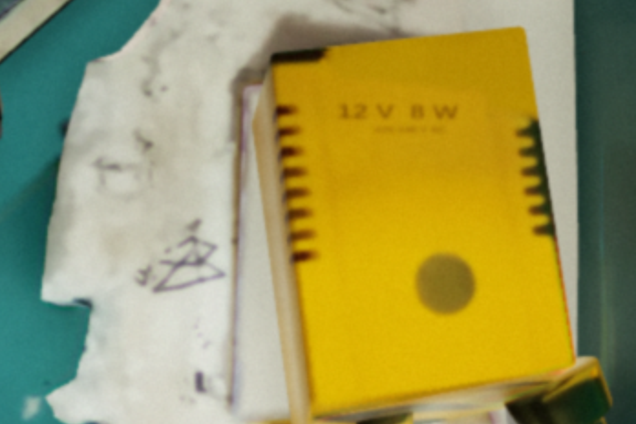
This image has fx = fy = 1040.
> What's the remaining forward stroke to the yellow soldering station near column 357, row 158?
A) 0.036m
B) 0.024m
B
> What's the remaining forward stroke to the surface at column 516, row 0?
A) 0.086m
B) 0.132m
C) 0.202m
A
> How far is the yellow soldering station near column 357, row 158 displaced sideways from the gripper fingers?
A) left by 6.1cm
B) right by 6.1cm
B
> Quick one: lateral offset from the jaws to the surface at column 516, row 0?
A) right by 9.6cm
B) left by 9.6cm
A
